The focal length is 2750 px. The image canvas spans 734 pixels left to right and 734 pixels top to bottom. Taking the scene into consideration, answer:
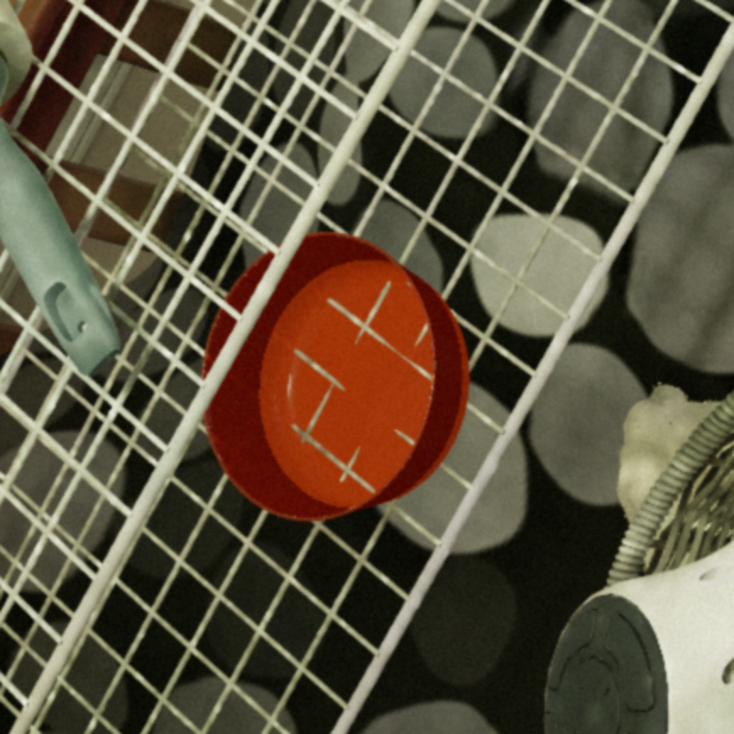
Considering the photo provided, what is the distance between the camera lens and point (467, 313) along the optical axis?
130.1cm

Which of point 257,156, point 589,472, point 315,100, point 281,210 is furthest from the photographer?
point 281,210

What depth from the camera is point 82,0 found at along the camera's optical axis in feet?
3.317

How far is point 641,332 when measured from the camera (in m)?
1.245

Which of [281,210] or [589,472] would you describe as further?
[281,210]

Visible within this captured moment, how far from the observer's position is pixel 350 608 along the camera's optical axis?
1322 millimetres

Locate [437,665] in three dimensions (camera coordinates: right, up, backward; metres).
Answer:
(0.033, -0.141, -1.303)

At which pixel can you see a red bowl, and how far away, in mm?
[269, 447], 1160 mm

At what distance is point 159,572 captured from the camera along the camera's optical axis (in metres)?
1.367

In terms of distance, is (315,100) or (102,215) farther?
(102,215)

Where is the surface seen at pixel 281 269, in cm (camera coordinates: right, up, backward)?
(-2.9, 3.3, -94.4)

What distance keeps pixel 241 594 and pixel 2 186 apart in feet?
1.413

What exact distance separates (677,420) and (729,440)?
0.873ft

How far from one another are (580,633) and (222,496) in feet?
1.906

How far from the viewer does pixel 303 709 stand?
132.9 cm

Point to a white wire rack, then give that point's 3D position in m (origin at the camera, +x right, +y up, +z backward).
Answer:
(672, 141), at (0.120, 0.089, -1.080)

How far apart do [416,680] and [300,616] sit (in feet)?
0.223

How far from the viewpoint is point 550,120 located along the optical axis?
128.6 cm

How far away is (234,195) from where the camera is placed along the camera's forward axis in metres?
0.957
